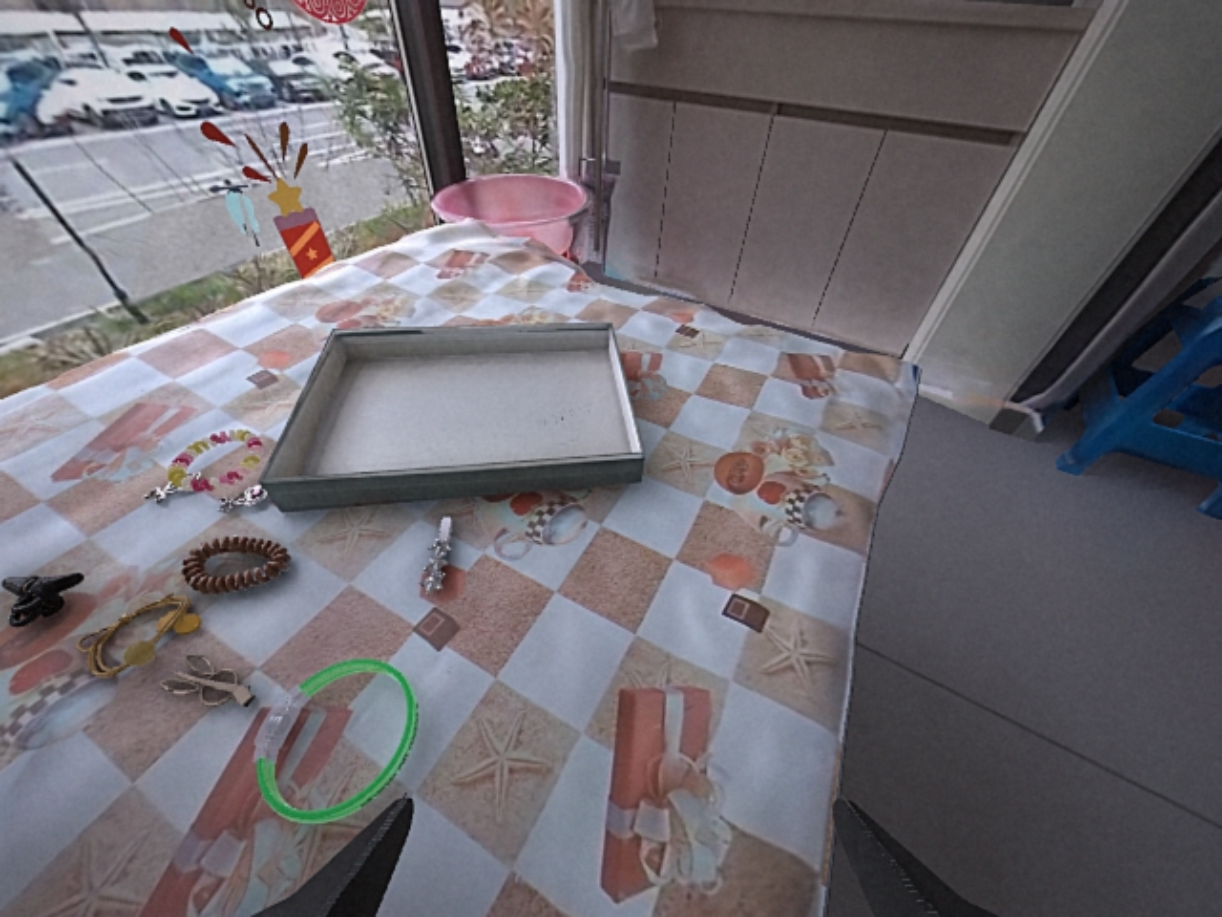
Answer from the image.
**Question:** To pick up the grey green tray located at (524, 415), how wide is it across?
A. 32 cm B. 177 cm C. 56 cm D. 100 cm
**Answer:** A.

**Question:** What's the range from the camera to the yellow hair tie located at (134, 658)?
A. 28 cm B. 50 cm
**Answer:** A.

